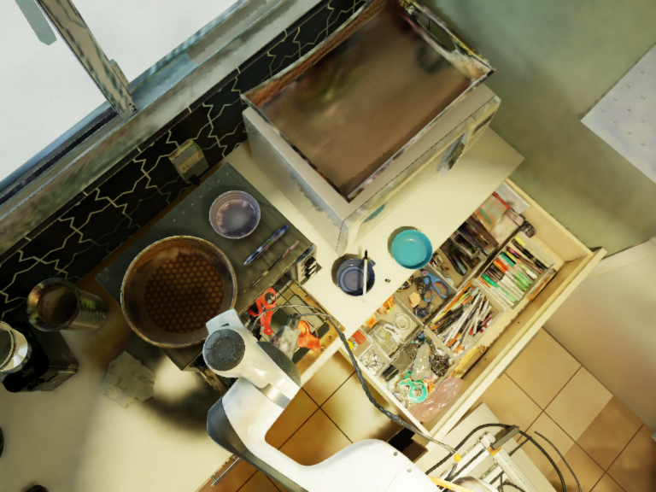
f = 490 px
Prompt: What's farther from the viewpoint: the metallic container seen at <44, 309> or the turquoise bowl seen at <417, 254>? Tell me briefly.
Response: That would be the turquoise bowl.

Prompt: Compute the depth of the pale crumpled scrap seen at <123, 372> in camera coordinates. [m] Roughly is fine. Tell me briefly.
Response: 1.3 m from the camera.

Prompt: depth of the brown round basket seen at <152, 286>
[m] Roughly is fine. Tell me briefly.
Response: 1.1 m.

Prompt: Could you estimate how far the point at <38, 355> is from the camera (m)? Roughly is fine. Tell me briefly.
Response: I'd say 1.2 m.

